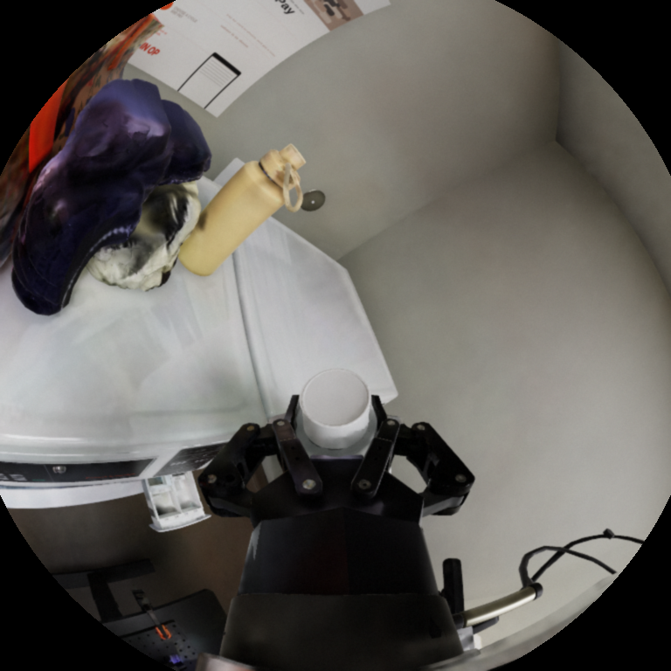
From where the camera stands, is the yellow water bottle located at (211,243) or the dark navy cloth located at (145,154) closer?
the dark navy cloth
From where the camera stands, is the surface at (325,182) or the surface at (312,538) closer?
the surface at (312,538)
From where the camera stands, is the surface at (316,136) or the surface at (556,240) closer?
the surface at (316,136)
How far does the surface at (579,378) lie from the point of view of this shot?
68.6 centimeters
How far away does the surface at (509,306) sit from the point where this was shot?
88.2 centimeters
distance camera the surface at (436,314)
104.3 centimeters
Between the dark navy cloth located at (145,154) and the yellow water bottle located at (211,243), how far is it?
18.3 centimeters
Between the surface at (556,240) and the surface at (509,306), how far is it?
40.7 centimeters
